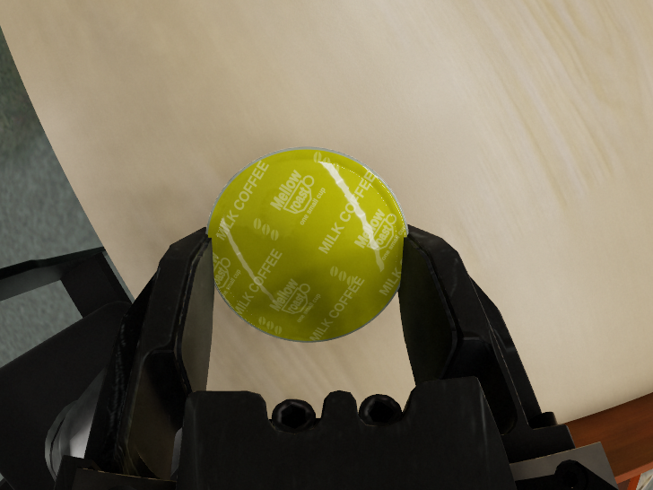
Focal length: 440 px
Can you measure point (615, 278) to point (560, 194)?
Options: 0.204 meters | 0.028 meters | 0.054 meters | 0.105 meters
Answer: 0.054 meters
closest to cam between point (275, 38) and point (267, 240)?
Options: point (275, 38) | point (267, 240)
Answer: point (267, 240)
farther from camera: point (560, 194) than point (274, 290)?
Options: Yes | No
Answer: Yes
